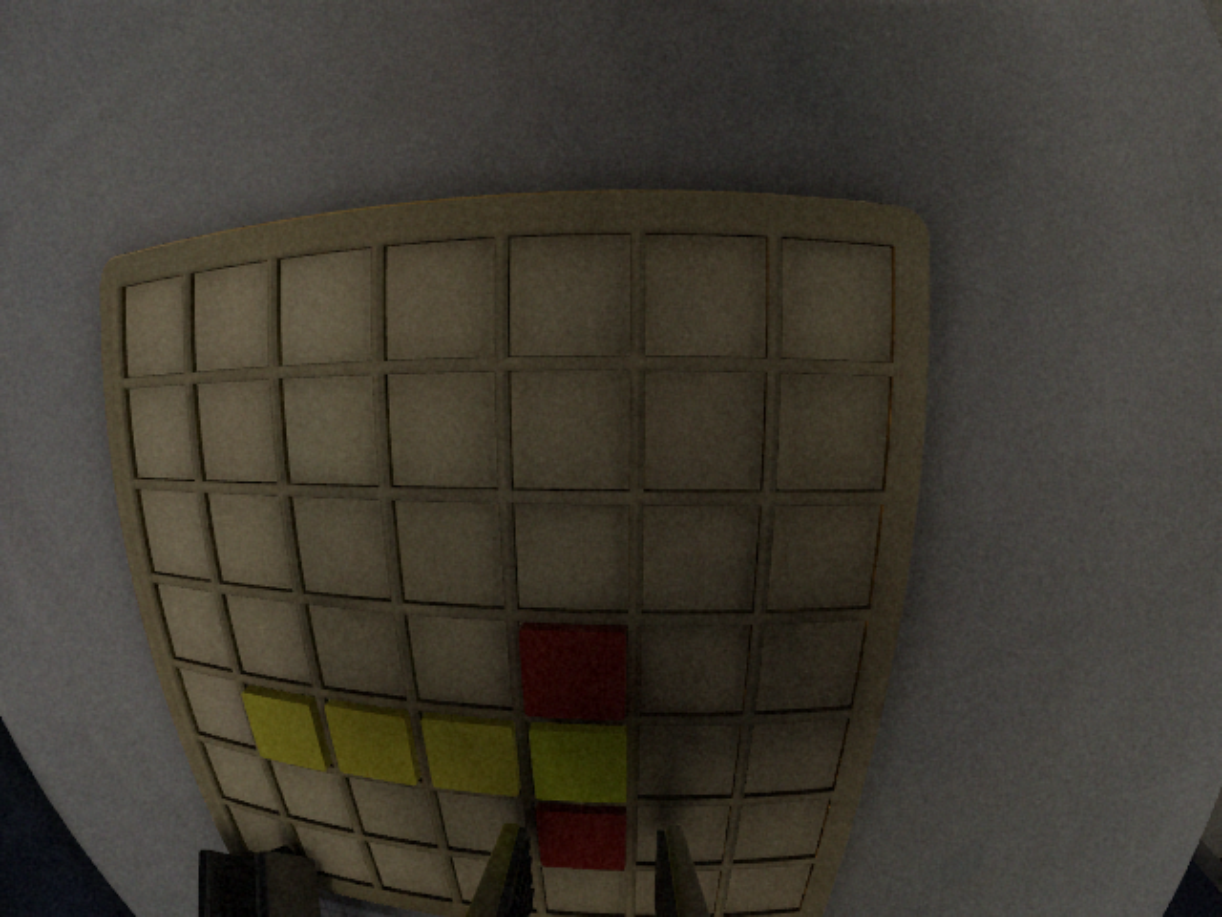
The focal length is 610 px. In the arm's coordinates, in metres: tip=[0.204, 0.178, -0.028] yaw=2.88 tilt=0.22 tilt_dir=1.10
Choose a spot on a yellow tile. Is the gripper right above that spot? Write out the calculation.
Yellow tile: pixel (556, 768)
Where the gripper would land: (597, 821)
Error right in the image ≈ -0.011 m
Error up in the image ≈ 0.020 m
Image right, in the arm's axes = (cos(yaw), sin(yaw)) = (cos(2.88), sin(2.88)) = (-0.966, 0.259)
Image up, in the arm's axes = (-sin(yaw), cos(yaw)) = (-0.259, -0.966)
Move = error right × image right + error up × image up = -0.011 × (-0.966, 0.259) + 0.020 × (-0.259, -0.966) = (0.005, -0.022) m
Goal = tip + move = (0.204, 0.178) + (0.005, -0.022) = (0.209, 0.156) m
Distance to move = √(0.005² + (-0.022)²) = 0.023 m
Lined up (within 0.02 m)? 0.023 ≥ 0.02, so no
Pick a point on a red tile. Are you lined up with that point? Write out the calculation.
Red tile: pixel (554, 665)
Where the gripper would land: (597, 821)
Error right in the image ≈ -0.010 m
Error up in the image ≈ 0.053 m
Image right, in the arm's axes = (cos(yaw), sin(yaw)) = (cos(2.88), sin(2.88)) = (-0.966, 0.259)
Image up, in the arm's axes = (-sin(yaw), cos(yaw)) = (-0.259, -0.966)
Move = error right × image right + error up × image up = -0.010 × (-0.966, 0.259) + 0.053 × (-0.259, -0.966) = (-0.004, -0.054) m
Goal = tip + move = (0.204, 0.178) + (-0.004, -0.054) = (0.200, 0.124) m
Distance to move = √((-0.004)² + (-0.054)²) = 0.054 m
Lined up (within 0.02 m)? 0.054 ≥ 0.02, so no
